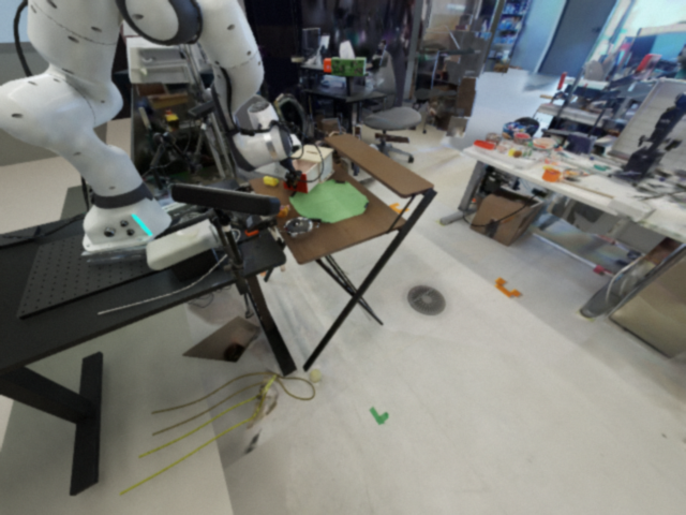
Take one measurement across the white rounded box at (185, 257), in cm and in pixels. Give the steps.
True size ≈ 14.9 cm
Edge pixels: (173, 225), (193, 277)
Apparent size = √((193 − 173)² + (277 − 225)²) = 56 px
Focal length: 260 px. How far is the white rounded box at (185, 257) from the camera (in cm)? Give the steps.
Distance = focal length × true size ÷ apparent size = 260 × 14.9 ÷ 56 = 69.2 cm
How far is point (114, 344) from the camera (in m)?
1.379
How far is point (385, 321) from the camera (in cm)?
148.5
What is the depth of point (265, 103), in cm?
77.4
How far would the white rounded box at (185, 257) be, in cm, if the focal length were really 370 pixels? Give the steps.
Distance = focal length × true size ÷ apparent size = 370 × 14.9 ÷ 56 = 98.4 cm
